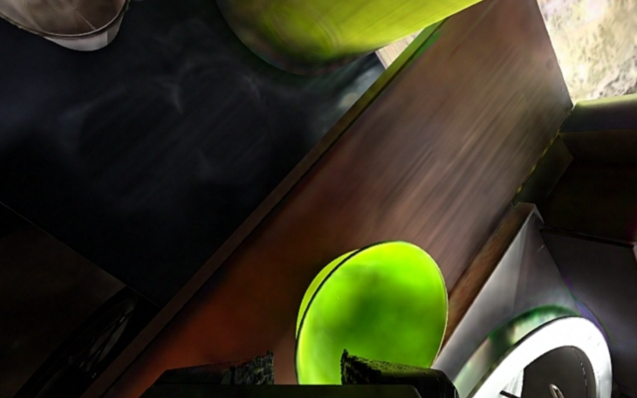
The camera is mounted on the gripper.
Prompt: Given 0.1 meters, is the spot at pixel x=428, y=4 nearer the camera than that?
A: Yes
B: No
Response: B

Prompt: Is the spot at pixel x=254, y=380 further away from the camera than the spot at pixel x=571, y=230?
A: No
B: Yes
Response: A

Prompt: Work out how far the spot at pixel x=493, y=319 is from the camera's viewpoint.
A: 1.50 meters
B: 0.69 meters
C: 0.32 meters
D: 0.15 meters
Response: C

